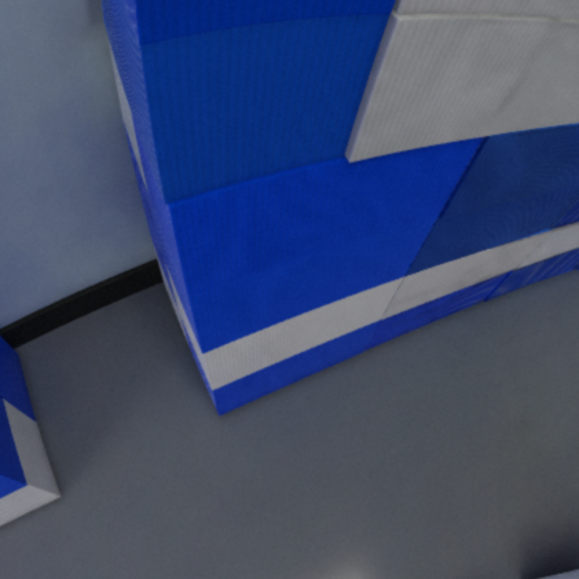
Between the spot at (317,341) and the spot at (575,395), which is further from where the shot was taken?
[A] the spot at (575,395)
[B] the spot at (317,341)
[A] the spot at (575,395)
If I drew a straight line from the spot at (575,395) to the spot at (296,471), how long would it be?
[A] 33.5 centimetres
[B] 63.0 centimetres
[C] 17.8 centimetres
[B] 63.0 centimetres
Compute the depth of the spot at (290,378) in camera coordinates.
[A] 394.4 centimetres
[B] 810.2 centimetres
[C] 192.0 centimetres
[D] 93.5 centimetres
[D] 93.5 centimetres
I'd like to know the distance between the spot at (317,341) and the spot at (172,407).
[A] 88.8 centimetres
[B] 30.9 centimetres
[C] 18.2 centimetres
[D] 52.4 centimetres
[B] 30.9 centimetres
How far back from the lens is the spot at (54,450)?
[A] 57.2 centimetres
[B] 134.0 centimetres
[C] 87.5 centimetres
[C] 87.5 centimetres
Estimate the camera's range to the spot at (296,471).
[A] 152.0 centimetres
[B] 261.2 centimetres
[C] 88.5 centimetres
[C] 88.5 centimetres
